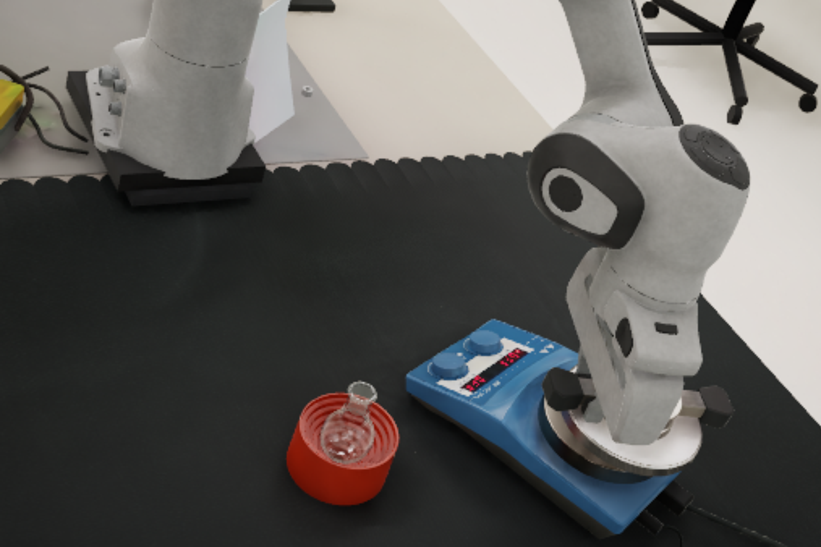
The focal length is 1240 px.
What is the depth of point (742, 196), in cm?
99.8
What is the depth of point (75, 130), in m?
1.44
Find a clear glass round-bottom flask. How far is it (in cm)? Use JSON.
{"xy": [347, 445], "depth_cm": 112.3}
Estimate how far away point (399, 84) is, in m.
1.78
